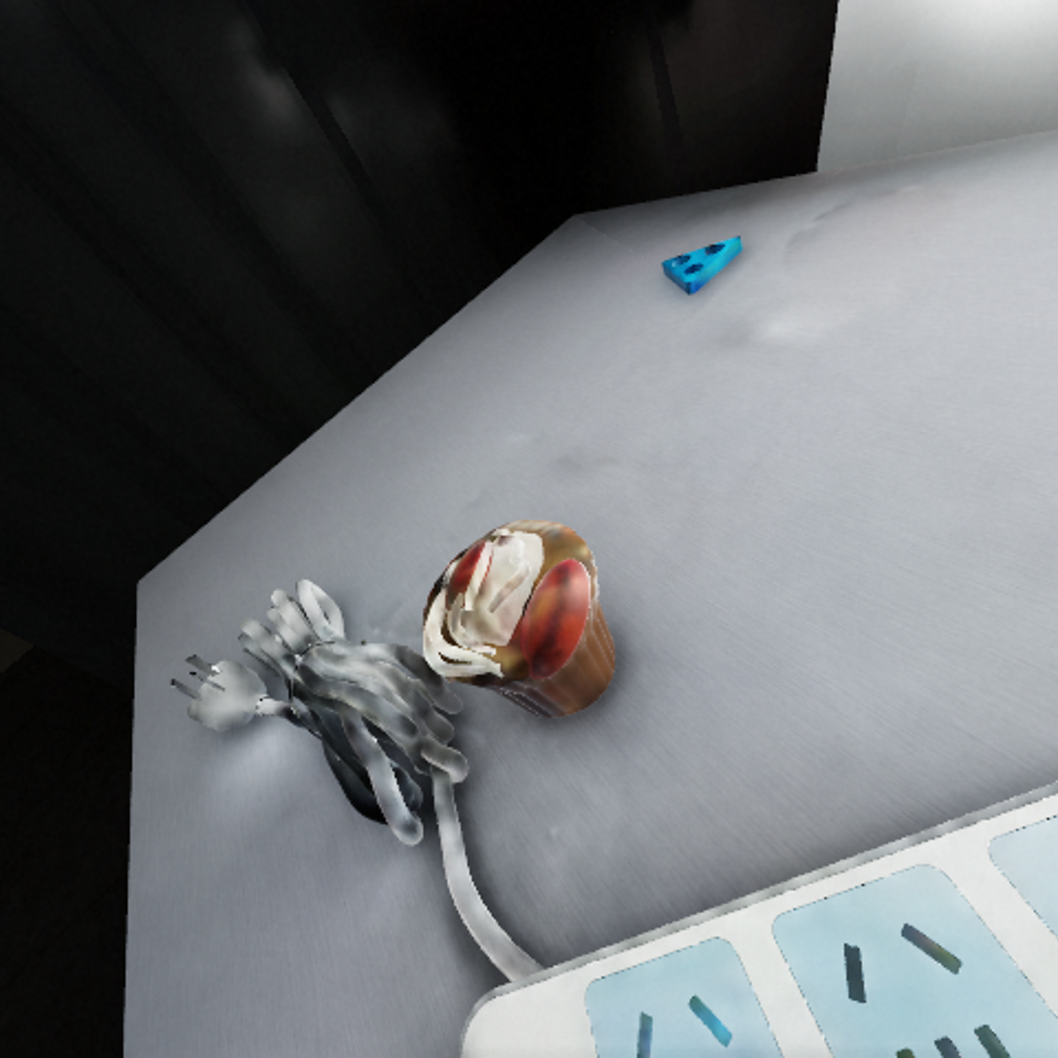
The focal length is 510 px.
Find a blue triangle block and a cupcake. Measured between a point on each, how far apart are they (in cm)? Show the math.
Blue triangle block: at (688, 272), depth ≈ 35.3 cm
Cupcake: at (483, 607), depth ≈ 16.2 cm
Difference in the image plane ≈ 24.6 cm
Depth difference = 35.3 - 16.2 = 19.1 cm
Distance = sqrt(difference in the image plane^2 + depth difference^2) = sqrt(24.6^2 + 19.1^2) = 31.1 cm
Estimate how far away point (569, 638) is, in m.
0.146
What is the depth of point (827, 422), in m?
0.219
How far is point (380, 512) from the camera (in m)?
0.355
